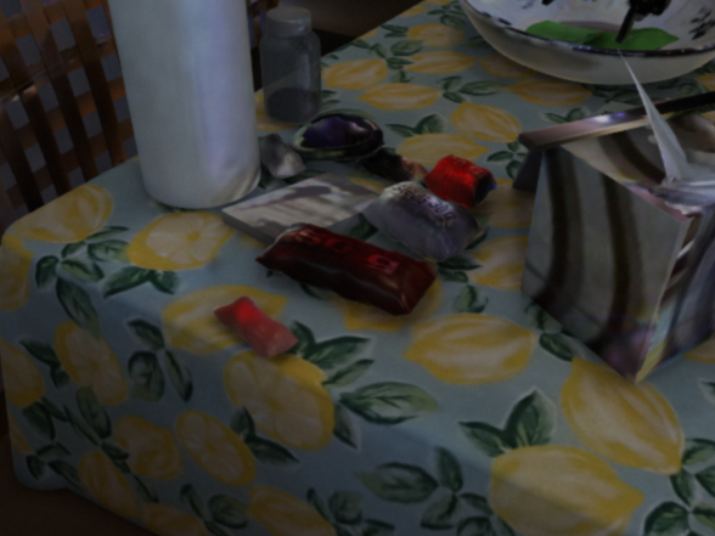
(1) Let's figure out how wide the silver snack packet at 446,233 is.
Solution: 4.6 centimeters
(2) the paper towel roll at 178,107 or the striped tissue box at 636,246 nearer to camera
Solution: the striped tissue box
(3) Guess the length of the silver snack packet at 446,233.
Solution: 8.0 centimeters
(4) Taking depth into account, what's the distance between the silver snack packet at 446,233 and the dark red snack packet at 338,260?
Solution: 8.4 centimeters
(5) Estimate depth: the silver snack packet at 446,233.
Solution: 56.1 centimeters
(6) What is the direct line distance between the paper towel roll at 178,107 and the striped tissue box at 636,246?
Solution: 34.9 centimeters
